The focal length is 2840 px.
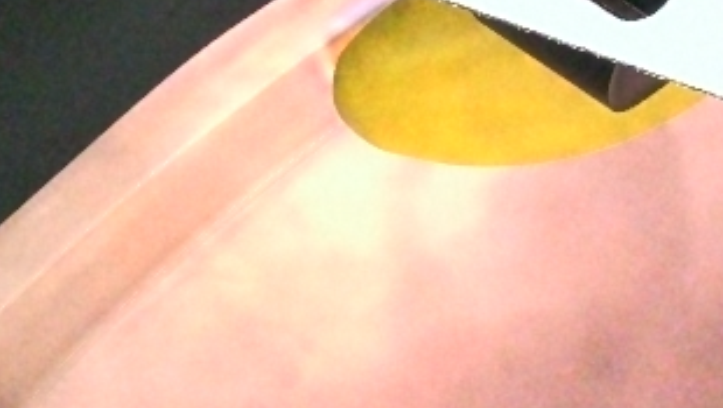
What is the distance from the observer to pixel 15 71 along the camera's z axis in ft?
1.449

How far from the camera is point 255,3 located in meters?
0.444

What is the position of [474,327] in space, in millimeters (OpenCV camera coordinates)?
(16, 17, 400)

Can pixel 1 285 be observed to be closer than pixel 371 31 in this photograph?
No

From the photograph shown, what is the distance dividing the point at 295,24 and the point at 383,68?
9.2 cm

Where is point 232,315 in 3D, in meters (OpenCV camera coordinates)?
(-0.018, 0.016, 0.406)

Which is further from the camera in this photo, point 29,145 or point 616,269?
point 29,145

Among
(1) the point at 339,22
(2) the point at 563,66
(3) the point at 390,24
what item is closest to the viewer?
(2) the point at 563,66

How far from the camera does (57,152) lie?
431 millimetres

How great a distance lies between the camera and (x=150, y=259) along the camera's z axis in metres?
0.411

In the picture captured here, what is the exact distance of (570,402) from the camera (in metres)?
0.390

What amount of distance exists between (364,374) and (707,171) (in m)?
0.059

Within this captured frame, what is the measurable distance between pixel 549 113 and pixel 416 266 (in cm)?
8.4

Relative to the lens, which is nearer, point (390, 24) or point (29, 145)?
point (390, 24)

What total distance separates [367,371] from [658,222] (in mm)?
48

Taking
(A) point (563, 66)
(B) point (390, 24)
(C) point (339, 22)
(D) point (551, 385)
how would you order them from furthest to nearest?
(C) point (339, 22), (D) point (551, 385), (B) point (390, 24), (A) point (563, 66)

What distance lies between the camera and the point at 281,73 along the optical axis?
1.376ft

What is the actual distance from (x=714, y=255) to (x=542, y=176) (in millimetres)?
29

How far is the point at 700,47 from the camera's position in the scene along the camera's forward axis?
21.4 cm

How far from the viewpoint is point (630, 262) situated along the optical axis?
1.322 feet

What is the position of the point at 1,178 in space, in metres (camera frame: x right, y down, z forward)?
(-0.054, -0.004, 0.429)

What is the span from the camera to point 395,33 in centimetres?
33.4
